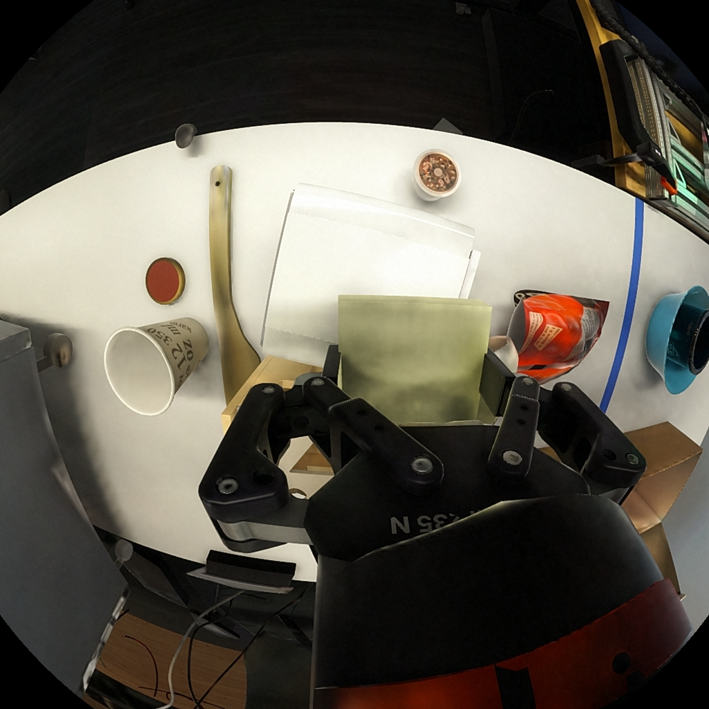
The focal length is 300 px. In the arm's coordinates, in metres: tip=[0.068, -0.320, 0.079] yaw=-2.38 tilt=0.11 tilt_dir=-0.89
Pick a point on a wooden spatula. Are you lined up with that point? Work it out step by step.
Wooden spatula: at (236, 347)
Where the gripper would land: (402, 344)
Gap right in the image ~ -0.165 m
Gap up in the image ~ -0.044 m
Image right, in the arm's axes = (cos(yaw), sin(yaw)) = (cos(-2.38), sin(-2.38)) = (-0.724, -0.690)
Image up, in the arm's axes = (-sin(yaw), cos(yaw)) = (0.690, -0.724)
Move = gap right * image right + gap up * image up = -0.165 * (-0.724, -0.690) + (-0.044) * (0.690, -0.724) = (0.089, 0.146) m
New position = tip + move = (0.068, -0.320) + (0.089, 0.146) = (0.157, -0.174) m
Length of the move = sqrt(0.089**2 + 0.146**2) = 0.171 m
Lined up (within 0.02 m)? 0.171 >= 0.02, so no
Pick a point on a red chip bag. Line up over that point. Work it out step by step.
Red chip bag: at (577, 324)
Where the gripper would land: (402, 344)
Gap right in the image ~ 0.186 m
Gap up in the image ~ 0.007 m
Image right, in the arm's axes = (cos(yaw), sin(yaw)) = (cos(-2.38), sin(-2.38)) = (-0.724, -0.690)
Image up, in the arm's axes = (-sin(yaw), cos(yaw)) = (0.690, -0.724)
Move = gap right * image right + gap up * image up = 0.186 * (-0.724, -0.690) + 0.007 * (0.690, -0.724) = (-0.130, -0.133) m
New position = tip + move = (0.068, -0.320) + (-0.130, -0.133) = (-0.062, -0.453) m
Length of the move = sqrt((-0.130)**2 + (-0.133)**2) = 0.186 m
Already lined up (within 0.02 m)? 0.186 >= 0.02, so no
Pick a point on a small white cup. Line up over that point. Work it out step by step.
Small white cup: at (435, 169)
Where the gripper would land: (402, 344)
Gap right in the image ~ 0.041 m
Gap up in the image ~ 0.137 m
Image right, in the arm's axes = (cos(yaw), sin(yaw)) = (cos(-2.38), sin(-2.38)) = (-0.724, -0.690)
Image up, in the arm's axes = (-sin(yaw), cos(yaw)) = (0.690, -0.724)
Move = gap right * image right + gap up * image up = 0.041 * (-0.724, -0.690) + 0.137 * (0.690, -0.724) = (0.065, -0.127) m
New position = tip + move = (0.068, -0.320) + (0.065, -0.127) = (0.133, -0.447) m
Length of the move = sqrt(0.065**2 + (-0.127)**2) = 0.143 m
Already lined up (within 0.02 m)? 0.143 >= 0.02, so no
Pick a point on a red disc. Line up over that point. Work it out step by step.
Red disc: at (165, 273)
Where the gripper would land: (402, 344)
Gap right in the image ~ -0.251 m
Gap up in the image ~ 0.047 m
Image right, in the arm's axes = (cos(yaw), sin(yaw)) = (cos(-2.38), sin(-2.38)) = (-0.724, -0.690)
Image up, in the arm's axes = (-sin(yaw), cos(yaw)) = (0.690, -0.724)
Move = gap right * image right + gap up * image up = -0.251 * (-0.724, -0.690) + 0.047 * (0.690, -0.724) = (0.214, 0.139) m
New position = tip + move = (0.068, -0.320) + (0.214, 0.139) = (0.282, -0.181) m
Length of the move = sqrt(0.214**2 + 0.139**2) = 0.255 m
Already lined up (within 0.02 m)? 0.255 >= 0.02, so no
